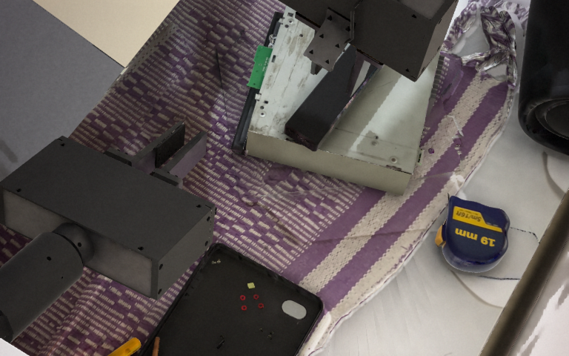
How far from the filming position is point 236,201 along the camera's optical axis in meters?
1.090

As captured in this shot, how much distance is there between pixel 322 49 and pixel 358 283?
0.238m

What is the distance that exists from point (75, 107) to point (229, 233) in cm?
57.9

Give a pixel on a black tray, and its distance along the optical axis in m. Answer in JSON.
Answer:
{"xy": [281, 312], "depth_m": 1.037}

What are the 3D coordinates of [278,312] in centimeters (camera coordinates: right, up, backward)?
(-0.6, -12.3, -103.7)

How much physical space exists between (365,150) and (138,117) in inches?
9.06

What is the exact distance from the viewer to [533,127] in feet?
3.673

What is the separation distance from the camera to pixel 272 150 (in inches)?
43.12

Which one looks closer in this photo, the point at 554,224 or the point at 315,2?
the point at 315,2

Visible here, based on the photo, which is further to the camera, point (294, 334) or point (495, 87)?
point (495, 87)

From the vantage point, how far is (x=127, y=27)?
204.1cm

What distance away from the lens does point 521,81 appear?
3.626 ft

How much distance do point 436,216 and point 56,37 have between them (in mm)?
750

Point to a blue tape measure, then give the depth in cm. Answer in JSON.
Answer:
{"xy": [475, 236], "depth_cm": 106.0}

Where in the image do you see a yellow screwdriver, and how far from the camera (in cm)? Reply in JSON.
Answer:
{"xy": [135, 342], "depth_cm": 100.2}

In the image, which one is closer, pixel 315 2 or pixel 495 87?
pixel 315 2

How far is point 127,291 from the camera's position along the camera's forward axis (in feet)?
3.402

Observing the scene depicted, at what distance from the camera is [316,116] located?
106.6 cm

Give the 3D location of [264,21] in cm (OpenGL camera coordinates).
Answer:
(-2.1, 16.5, -119.1)

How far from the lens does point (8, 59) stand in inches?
63.16
